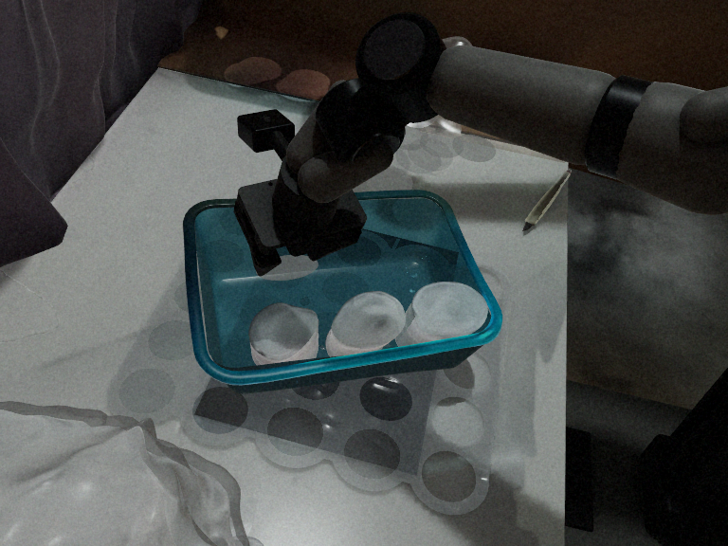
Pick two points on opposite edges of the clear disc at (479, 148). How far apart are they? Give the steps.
Real size ~ 4.5 cm
Opposite edges: (463, 148), (494, 148)
Size in the image = 494 - 463 = 31 px
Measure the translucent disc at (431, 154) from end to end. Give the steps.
Real size ~ 6.1 cm
Opposite edges: (408, 146), (452, 161)
Size in the image = sqrt((452 - 408)**2 + (161 - 146)**2) = 46 px
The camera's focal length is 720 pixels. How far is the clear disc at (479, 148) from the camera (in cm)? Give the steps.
Distance = focal length * real size / size in the image = 720 * 4.5 / 31 = 104.5 cm
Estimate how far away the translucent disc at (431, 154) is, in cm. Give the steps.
Distance = focal length * real size / size in the image = 720 * 6.1 / 46 = 95.5 cm
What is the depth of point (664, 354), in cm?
179.5
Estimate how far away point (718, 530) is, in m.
1.193
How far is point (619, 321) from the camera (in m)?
1.853
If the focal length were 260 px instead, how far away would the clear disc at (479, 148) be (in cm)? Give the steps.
Distance = focal length * real size / size in the image = 260 * 4.5 / 31 = 37.7 cm
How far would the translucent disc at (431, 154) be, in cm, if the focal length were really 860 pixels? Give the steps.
Distance = focal length * real size / size in the image = 860 * 6.1 / 46 = 114.0 cm
